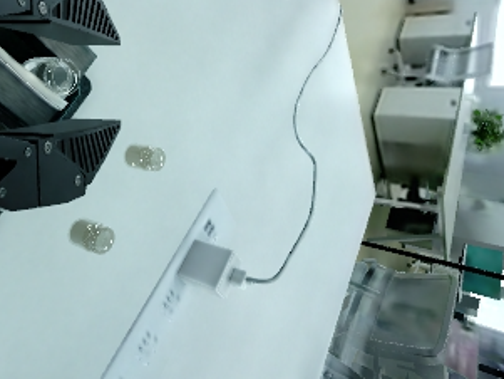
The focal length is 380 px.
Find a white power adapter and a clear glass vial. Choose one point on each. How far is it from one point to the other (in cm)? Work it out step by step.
White power adapter: at (215, 262), depth: about 36.4 cm
Clear glass vial: at (46, 67), depth: about 19.7 cm
Offset across the image: about 18.0 cm
Depth offset = 36.4 - 19.7 = 16.7 cm
Total distance = sqrt(offset across the image^2 + depth offset^2) = sqrt(18.0^2 + 16.7^2) = 24.6 cm
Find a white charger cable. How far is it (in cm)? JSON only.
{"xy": [238, 275], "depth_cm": 35.4}
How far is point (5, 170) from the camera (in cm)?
11.6
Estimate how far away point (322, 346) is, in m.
0.781
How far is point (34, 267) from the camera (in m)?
0.258
